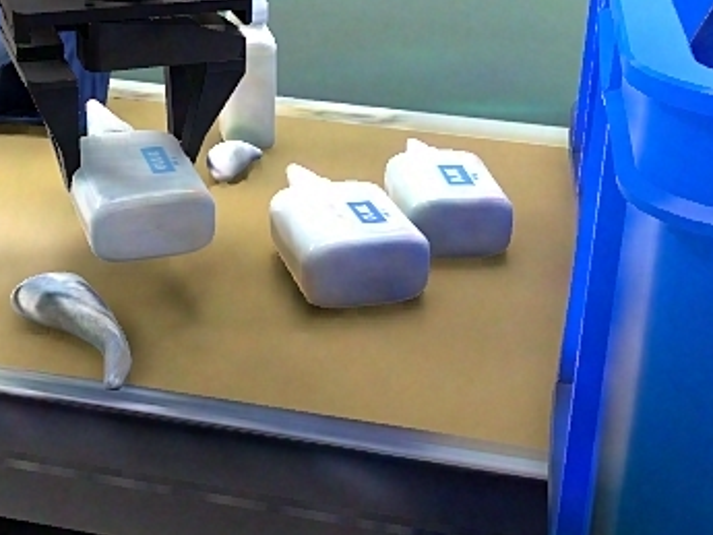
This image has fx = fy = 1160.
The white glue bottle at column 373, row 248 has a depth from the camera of 52.3 cm.
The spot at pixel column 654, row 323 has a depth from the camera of 24.8 cm.
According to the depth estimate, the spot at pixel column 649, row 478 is 25.9 cm from the camera.
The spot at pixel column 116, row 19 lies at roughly 48.1 cm from the camera.
